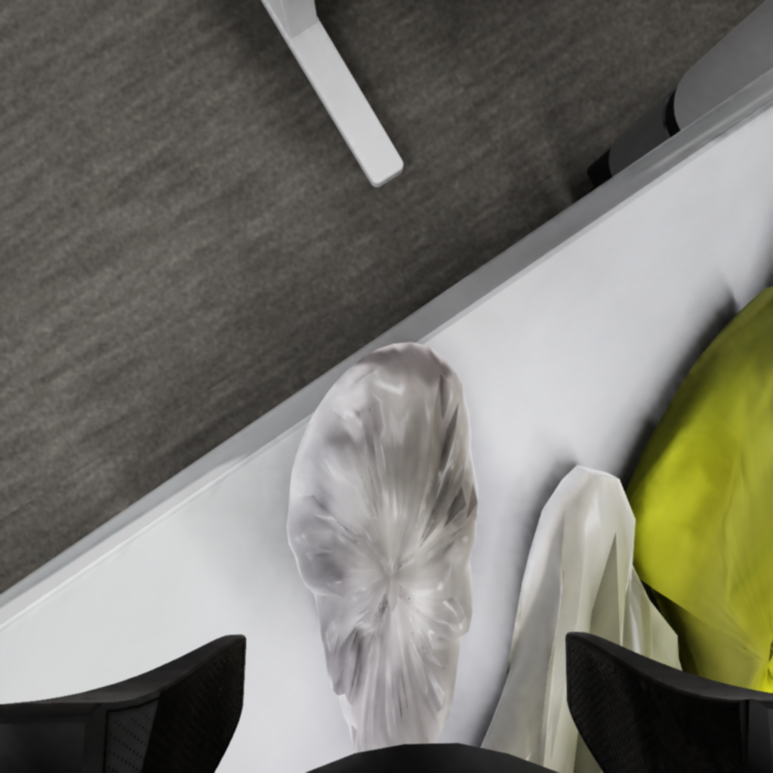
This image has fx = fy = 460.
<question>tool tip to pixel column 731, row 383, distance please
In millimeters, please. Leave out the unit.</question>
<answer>184</answer>
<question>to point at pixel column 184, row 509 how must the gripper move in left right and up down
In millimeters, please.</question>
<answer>108 left, then 31 up</answer>
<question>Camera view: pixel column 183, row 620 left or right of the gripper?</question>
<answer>left</answer>
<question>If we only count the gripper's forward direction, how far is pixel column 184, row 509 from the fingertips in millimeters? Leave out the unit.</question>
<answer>99</answer>
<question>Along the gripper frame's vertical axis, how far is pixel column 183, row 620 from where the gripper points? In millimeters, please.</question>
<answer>27 down</answer>
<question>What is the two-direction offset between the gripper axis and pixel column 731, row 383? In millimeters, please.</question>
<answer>147 right, then 92 up</answer>
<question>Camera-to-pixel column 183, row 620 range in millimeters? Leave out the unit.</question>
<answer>239</answer>
